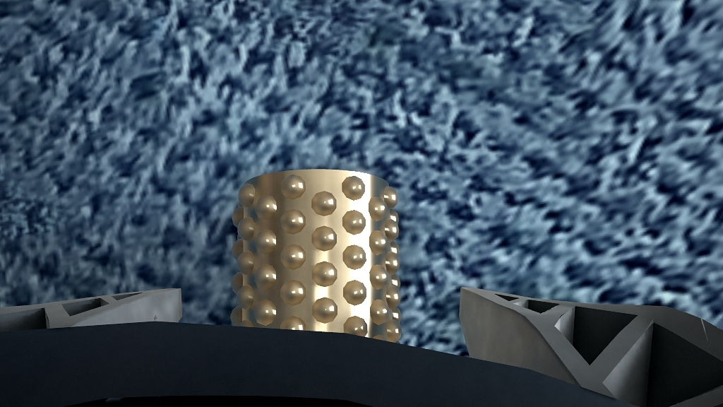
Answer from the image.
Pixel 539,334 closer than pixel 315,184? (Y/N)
Y

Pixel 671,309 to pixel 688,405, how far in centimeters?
2.1 centimeters

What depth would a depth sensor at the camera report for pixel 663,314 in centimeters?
8.6 centimeters

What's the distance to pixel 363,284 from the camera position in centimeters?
12.0 centimeters

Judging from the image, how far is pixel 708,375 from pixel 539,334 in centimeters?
1.5 centimeters

